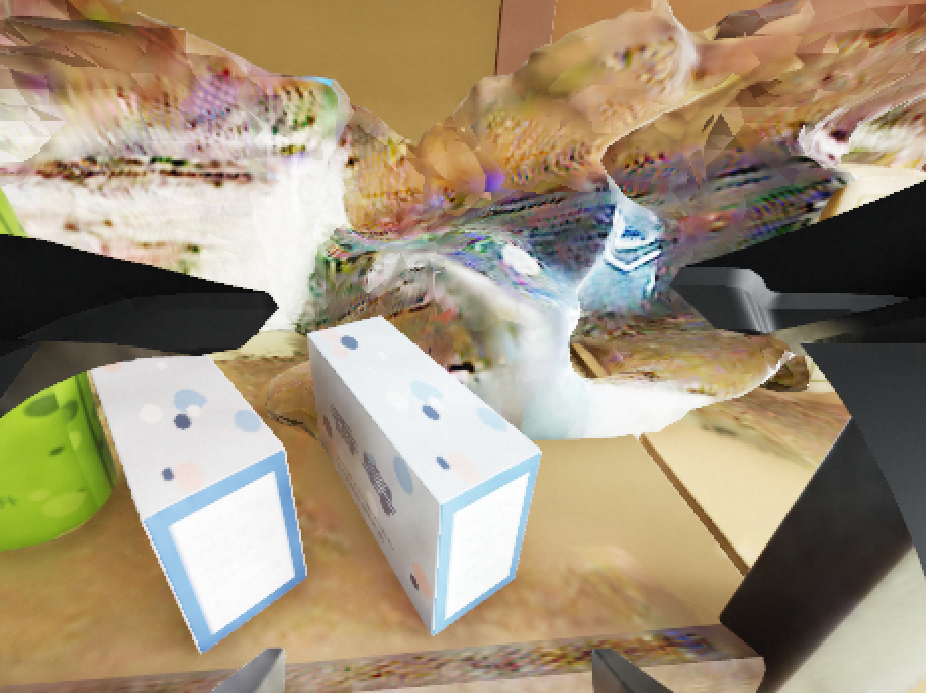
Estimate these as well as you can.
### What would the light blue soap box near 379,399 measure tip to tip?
About 4.4 inches

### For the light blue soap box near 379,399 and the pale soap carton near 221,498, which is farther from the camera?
The light blue soap box

